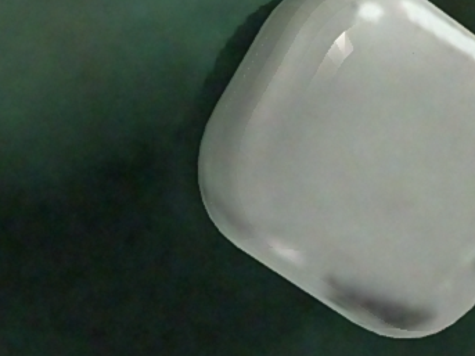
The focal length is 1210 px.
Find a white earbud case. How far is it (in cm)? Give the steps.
Location: (442, 175)
Opposite edges: (293, 282), (460, 25)
Size in the image = √((460 - 293)² + (282 - 25)²) = 306 px
Actual size ≈ 4.8 cm
Distance = focal length × actual size / size in the image = 1210 × 4.8 / 306 = 19.0 cm
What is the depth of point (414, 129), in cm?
18.4
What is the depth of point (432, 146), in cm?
18.5
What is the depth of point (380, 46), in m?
0.18
